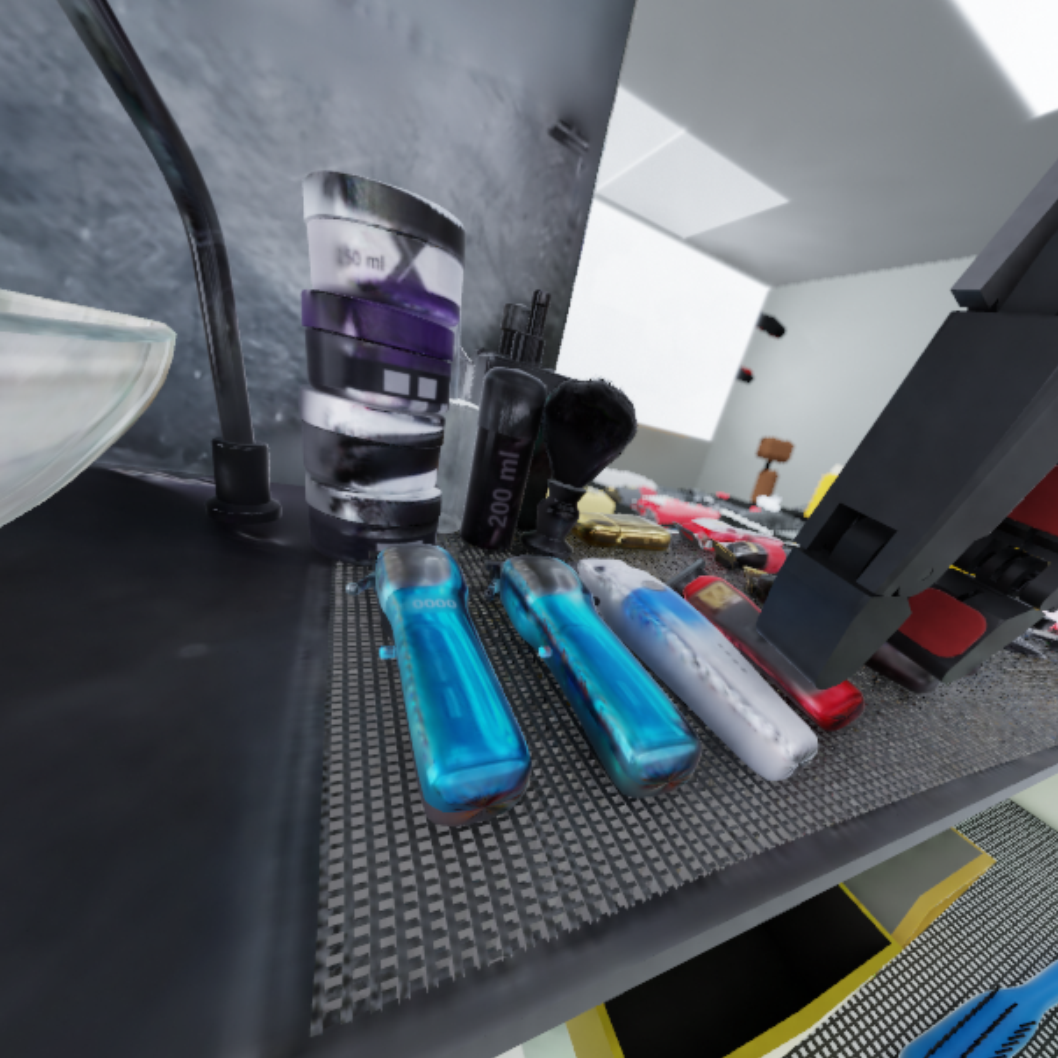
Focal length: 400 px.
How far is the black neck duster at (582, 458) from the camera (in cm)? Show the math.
Physical span ~ 14.8 cm
Edges: (565, 557), (597, 377)
Apparent span = sqrt((597 - 565)**2 + (557 - 377)**2) = 183 px
Depth = focal length * physical span / apparent span = 400 * 14.8 / 183 = 32.3 cm
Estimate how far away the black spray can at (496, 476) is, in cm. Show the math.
Physical span ~ 9.5 cm
Edges: (481, 547), (506, 435)
Apparent span = sqrt((506 - 481)**2 + (547 - 435)**2) = 115 px
Depth = focal length * physical span / apparent span = 400 * 9.5 / 115 = 33.0 cm
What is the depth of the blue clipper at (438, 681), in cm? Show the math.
Physical span ~ 3.5 cm
Edges: (402, 695), (491, 663)
Apparent span = sqrt((491 - 402)**2 + (695 - 663)**2) = 95 px
Depth = focal length * physical span / apparent span = 400 * 3.5 / 95 = 14.7 cm
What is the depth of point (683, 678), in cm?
20.3
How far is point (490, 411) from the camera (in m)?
0.31
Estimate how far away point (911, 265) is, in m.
0.52
